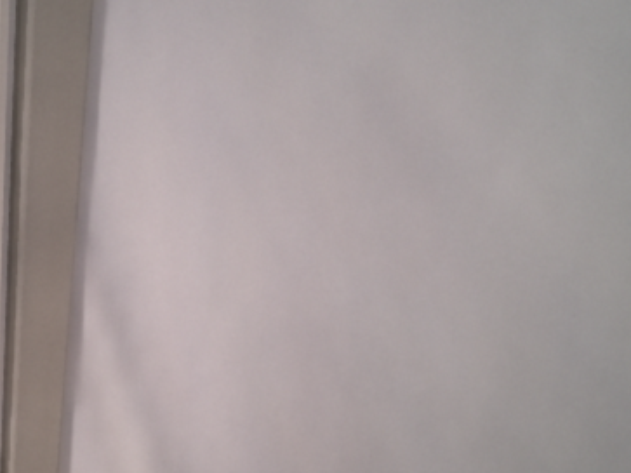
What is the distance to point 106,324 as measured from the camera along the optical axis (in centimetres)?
15.9

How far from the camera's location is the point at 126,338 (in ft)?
0.504

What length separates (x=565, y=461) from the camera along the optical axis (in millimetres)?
82

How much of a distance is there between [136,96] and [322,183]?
3.7 centimetres

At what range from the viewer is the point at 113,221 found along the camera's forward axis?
0.151 metres

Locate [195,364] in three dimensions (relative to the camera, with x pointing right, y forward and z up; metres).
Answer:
(-0.008, 0.135, -0.009)

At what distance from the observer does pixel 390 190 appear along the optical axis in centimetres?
9.6

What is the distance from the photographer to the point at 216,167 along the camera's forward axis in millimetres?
123

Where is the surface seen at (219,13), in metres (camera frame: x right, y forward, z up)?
(-0.006, 0.117, 0.013)

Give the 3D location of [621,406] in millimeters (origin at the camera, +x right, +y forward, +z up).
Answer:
(12, 77, -7)

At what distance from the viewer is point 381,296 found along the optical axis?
9.9 centimetres

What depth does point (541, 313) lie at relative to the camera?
0.082 m

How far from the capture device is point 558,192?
7.9 centimetres
